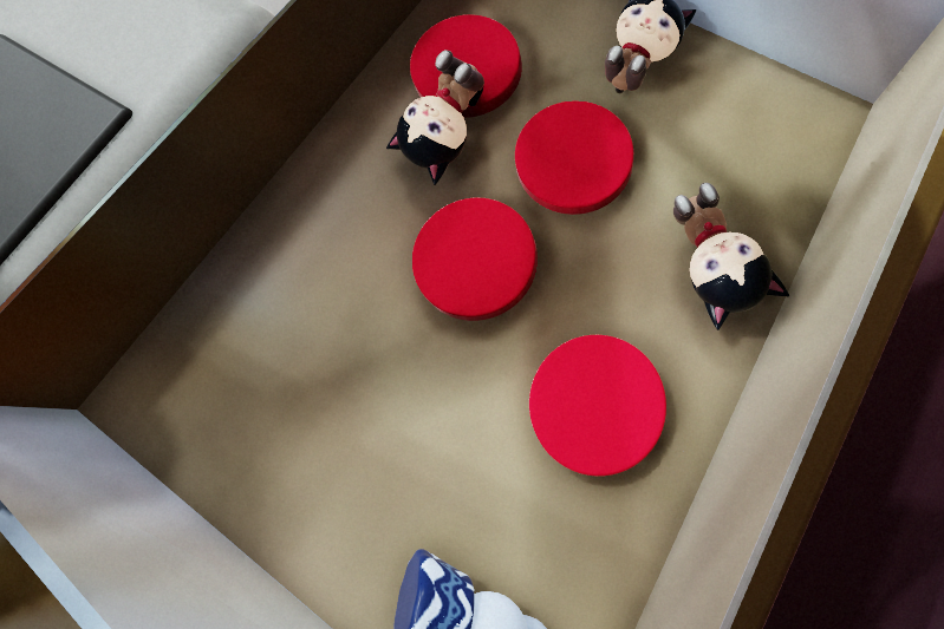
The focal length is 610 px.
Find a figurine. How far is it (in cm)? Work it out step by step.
Location: (424, 124)
Edges: (413, 163), (472, 65)
Apparent span = √((472 - 413)² + (163 - 65)²) = 114 px
Actual span ≈ 4.2 cm
Distance from the camera = focal length · actual span / apparent span = 610 · 4.2 / 114 = 22.5 cm
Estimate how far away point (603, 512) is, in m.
0.20
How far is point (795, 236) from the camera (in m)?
0.22
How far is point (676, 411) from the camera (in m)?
0.20
